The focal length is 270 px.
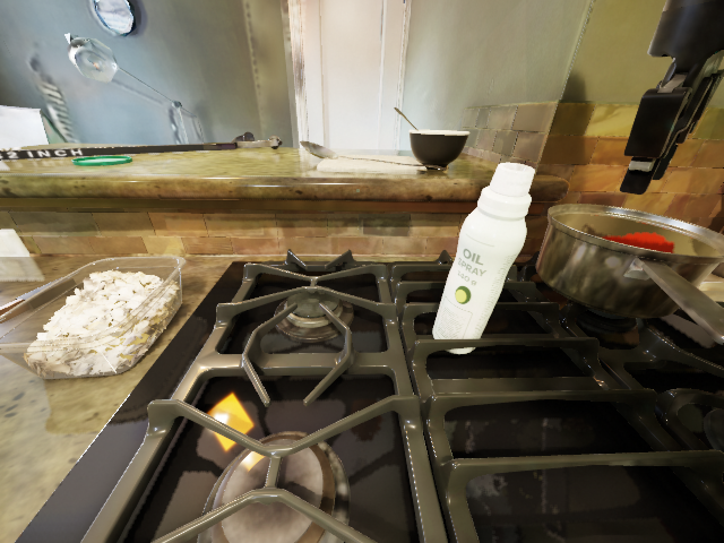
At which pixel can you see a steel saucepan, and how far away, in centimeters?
[576, 264], 33.2 centimeters

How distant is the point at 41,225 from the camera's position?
51.7 cm

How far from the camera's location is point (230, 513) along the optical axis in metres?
0.16

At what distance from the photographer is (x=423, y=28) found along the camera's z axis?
129.7 centimetres

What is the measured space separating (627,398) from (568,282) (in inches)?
5.83

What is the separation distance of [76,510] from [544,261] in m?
0.53

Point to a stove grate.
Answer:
(114, 518)

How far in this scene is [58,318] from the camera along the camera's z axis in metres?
0.33

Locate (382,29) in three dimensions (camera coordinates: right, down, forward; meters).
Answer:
(0.126, -1.451, 1.634)

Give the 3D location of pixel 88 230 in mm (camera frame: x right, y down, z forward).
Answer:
(-529, -80, 527)

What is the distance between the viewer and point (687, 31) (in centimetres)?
22.8

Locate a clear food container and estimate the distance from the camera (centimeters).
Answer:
(68, 360), 27.7 centimeters

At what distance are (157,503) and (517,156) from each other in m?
0.73

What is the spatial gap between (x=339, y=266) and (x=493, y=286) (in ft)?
0.91

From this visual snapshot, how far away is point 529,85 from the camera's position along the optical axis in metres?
0.55

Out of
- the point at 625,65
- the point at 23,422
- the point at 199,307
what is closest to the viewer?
the point at 23,422

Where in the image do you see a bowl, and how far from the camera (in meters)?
[438, 144], 0.489 meters

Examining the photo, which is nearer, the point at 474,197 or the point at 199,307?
the point at 199,307

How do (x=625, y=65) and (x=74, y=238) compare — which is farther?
(x=74, y=238)

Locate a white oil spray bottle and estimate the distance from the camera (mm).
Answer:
(492, 221), 218 mm

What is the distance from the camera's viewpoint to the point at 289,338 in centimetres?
35.7

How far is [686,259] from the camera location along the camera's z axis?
27.0 cm
